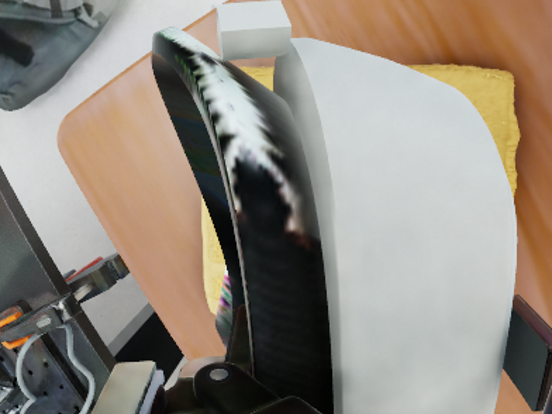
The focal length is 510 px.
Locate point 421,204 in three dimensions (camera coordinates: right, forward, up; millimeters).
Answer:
(31, 107, 1)

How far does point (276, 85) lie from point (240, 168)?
5.6 centimetres

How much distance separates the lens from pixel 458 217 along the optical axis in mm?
113

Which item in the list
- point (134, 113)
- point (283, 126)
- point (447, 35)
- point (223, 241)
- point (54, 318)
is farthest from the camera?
point (54, 318)

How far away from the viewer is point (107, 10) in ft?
3.201

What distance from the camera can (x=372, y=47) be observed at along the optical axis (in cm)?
27.7

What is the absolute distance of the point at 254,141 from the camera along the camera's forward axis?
0.113 meters

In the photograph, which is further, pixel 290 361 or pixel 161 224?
pixel 161 224

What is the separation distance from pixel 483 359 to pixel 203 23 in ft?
0.799

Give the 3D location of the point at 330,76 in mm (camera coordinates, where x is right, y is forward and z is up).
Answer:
(12, 110, 29)

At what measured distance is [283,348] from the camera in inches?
4.46

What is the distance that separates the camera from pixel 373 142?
10.4cm

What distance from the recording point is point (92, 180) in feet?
1.083

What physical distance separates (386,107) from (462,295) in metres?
0.048

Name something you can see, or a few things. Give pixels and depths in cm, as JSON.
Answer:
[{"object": "white curved shell", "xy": [331, 207], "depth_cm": 10.0}, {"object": "dark grey rucksack", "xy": [30, 17], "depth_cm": 95.8}]

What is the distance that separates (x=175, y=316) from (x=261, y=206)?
25.5 cm

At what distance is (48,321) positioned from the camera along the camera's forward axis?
14.42 inches

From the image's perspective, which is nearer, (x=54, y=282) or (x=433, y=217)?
(x=433, y=217)
